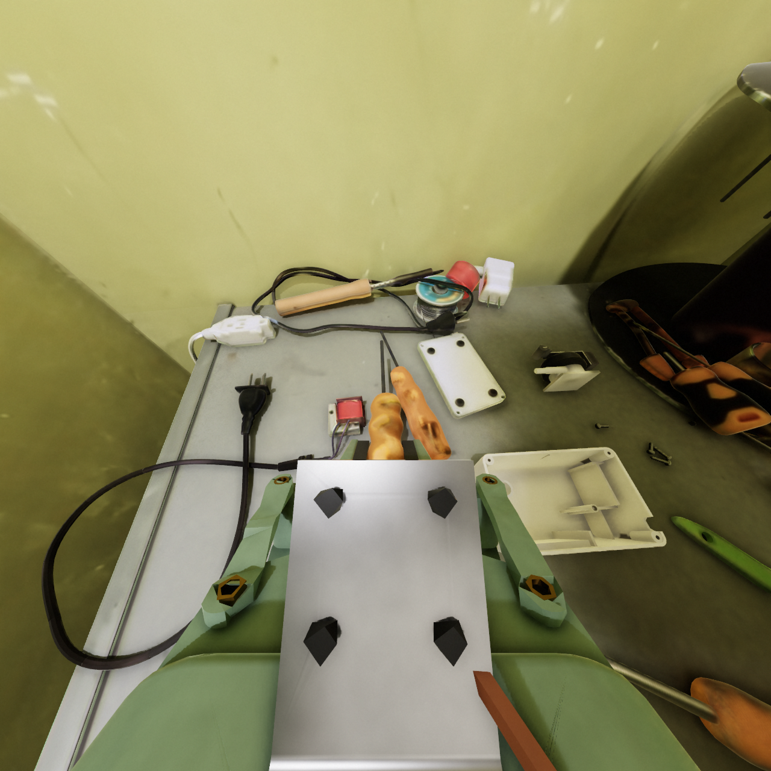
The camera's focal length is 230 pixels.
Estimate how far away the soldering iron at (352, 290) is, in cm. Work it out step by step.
True size: about 19.5 cm
Opposite edges: (276, 309), (432, 271)
Apparent size = sqrt((432 - 276)^2 + (309 - 271)^2) = 161 px
Depth = focal length * true size / apparent size = 230 * 19.5 / 161 = 27.9 cm
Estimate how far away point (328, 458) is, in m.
0.191
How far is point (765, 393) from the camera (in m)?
0.193
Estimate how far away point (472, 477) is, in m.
0.035
